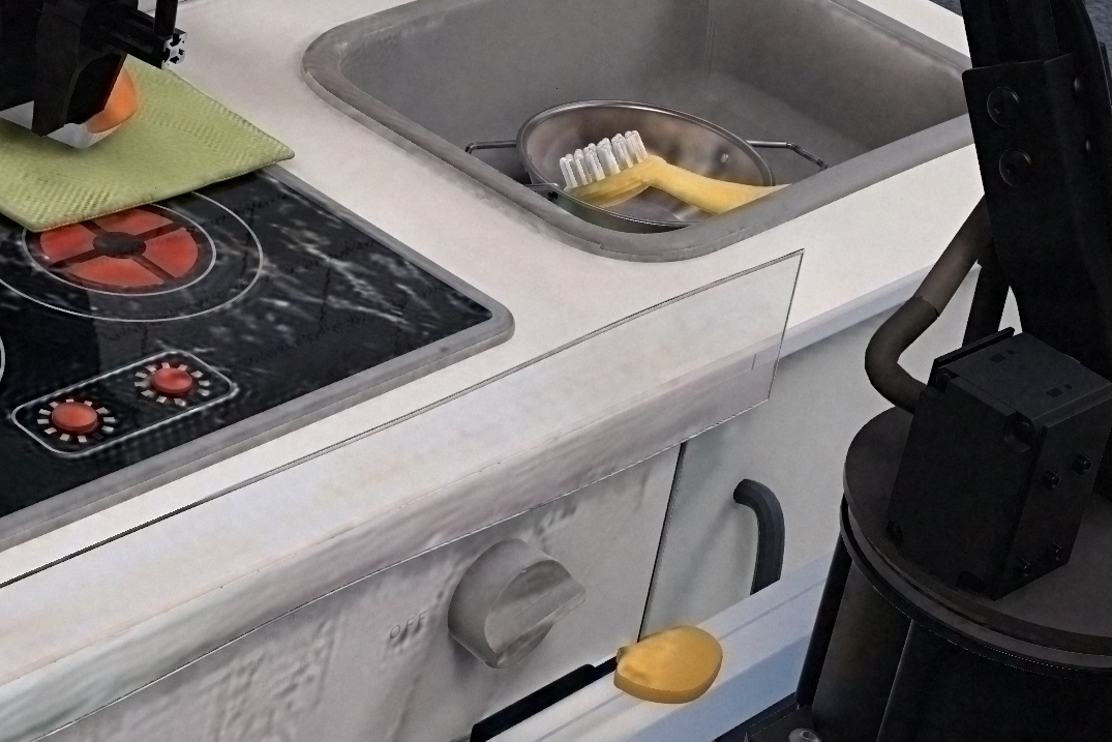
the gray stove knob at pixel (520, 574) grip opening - 38 mm.
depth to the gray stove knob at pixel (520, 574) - 927 mm.
